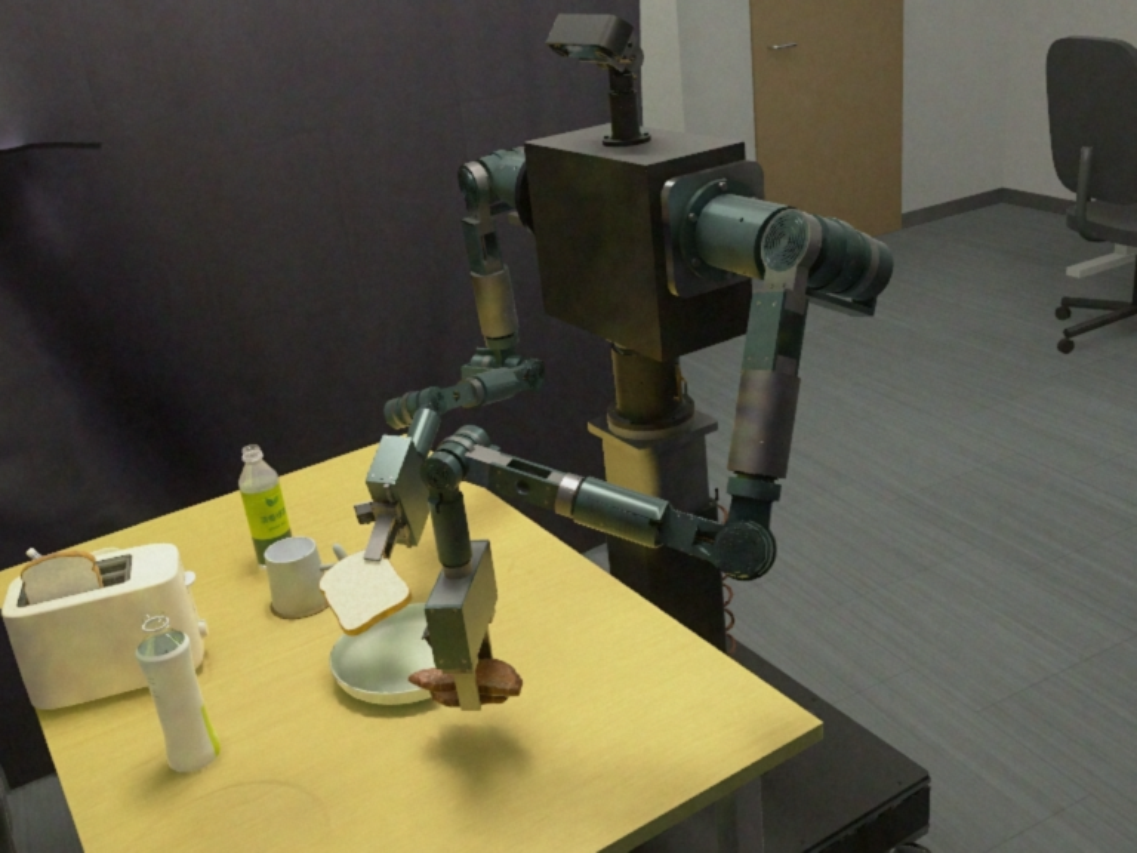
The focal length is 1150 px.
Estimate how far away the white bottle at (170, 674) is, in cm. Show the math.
Real size: about 21.2 cm
Edges: (151, 610), (198, 768)
Size in the image = sqrt((198 - 151)^2 + (768 - 610)^2) = 165 px
Depth = focal length * real size / size in the image = 1150 * 21.2 / 165 = 147.8 cm
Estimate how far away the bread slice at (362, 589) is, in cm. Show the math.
Real size: about 9.6 cm
Edges: (331, 608), (395, 570)
Size in the image = sqrt((395 - 331)^2 + (608 - 570)^2) = 74 px
Depth = focal length * real size / size in the image = 1150 * 9.6 / 74 = 149.2 cm
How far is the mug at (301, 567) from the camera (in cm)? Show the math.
Real size: about 11.9 cm
Edges: (296, 536), (308, 611)
Size in the image = sqrt((308 - 296)^2 + (611 - 536)^2) = 76 px
Depth = focal length * real size / size in the image = 1150 * 11.9 / 76 = 180.1 cm
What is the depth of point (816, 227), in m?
1.270
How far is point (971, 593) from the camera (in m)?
2.917
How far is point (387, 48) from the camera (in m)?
2.514
